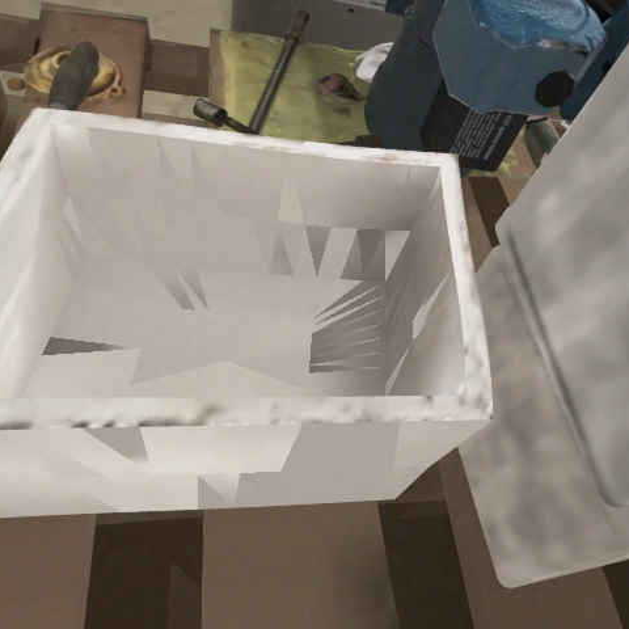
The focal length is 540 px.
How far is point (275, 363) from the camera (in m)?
0.355
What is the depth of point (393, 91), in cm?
49.2
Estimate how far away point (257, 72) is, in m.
0.541
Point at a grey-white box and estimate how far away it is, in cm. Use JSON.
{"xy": [621, 231], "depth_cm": 22.1}
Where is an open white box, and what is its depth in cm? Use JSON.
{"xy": [97, 337], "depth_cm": 33.2}
